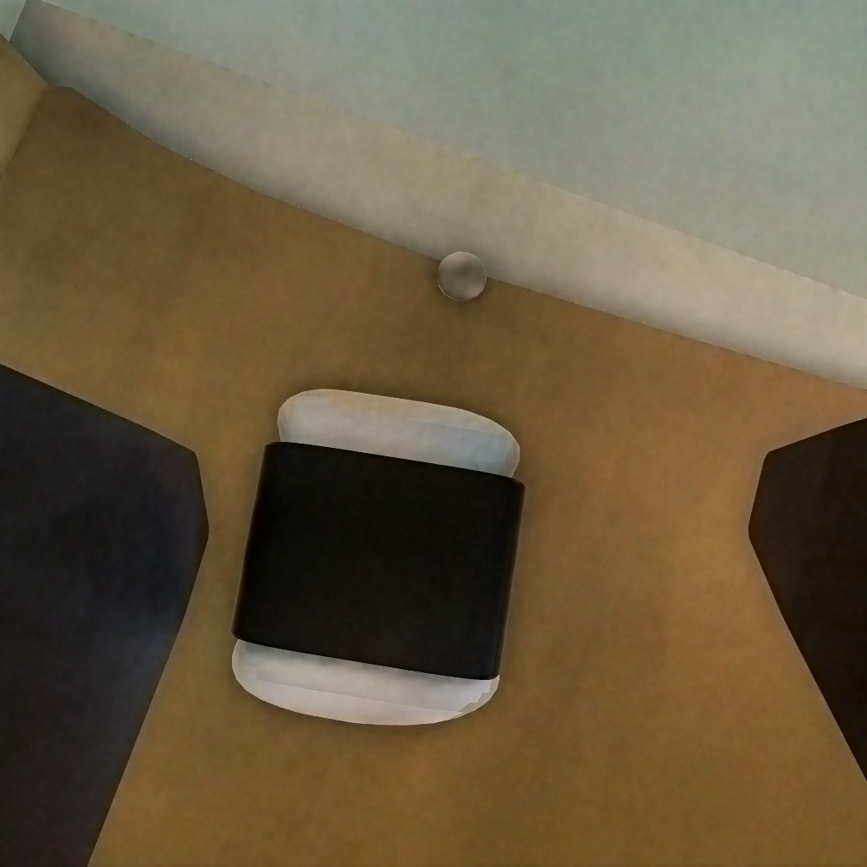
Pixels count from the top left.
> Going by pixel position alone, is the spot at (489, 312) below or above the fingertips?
above
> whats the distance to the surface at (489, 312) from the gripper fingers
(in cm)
3.5 centimetres
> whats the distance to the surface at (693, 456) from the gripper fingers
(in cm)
3.9 centimetres
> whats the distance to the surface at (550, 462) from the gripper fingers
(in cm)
2.6 centimetres
